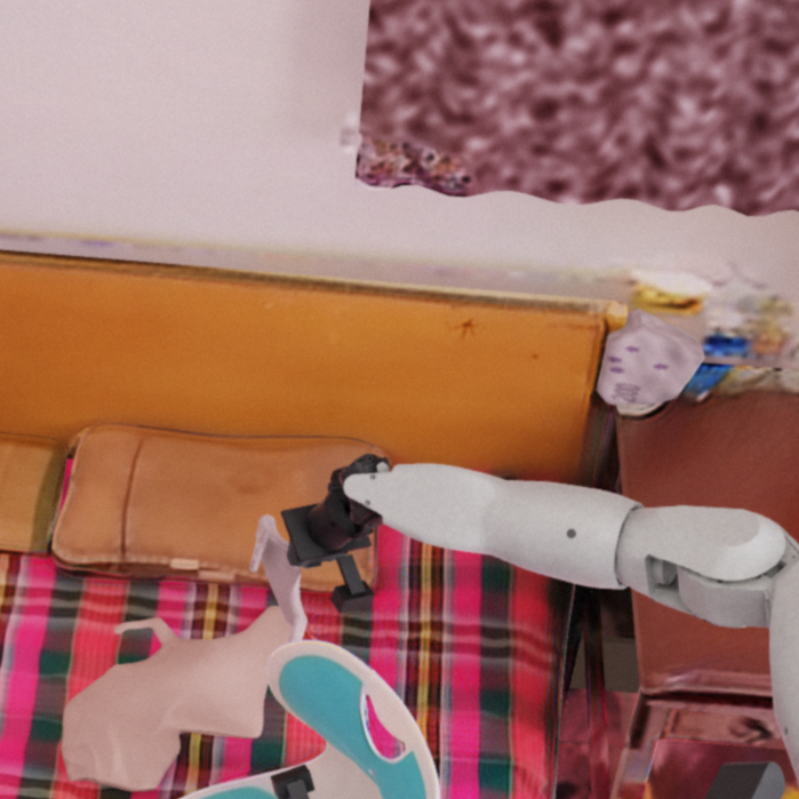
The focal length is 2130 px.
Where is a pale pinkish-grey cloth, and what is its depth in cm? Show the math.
Position in the image: (112, 749)
Edge pixels: (64, 712), (266, 692)
Apparent size = sqrt((266 - 64)^2 + (712 - 692)^2) = 203 px
Actual size: about 26.1 cm
Depth = focal length * actual size / apparent size = 2130 * 26.1 / 203 = 273.9 cm
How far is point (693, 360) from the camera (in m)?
2.781
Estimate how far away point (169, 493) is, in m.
2.891
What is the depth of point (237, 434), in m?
2.978
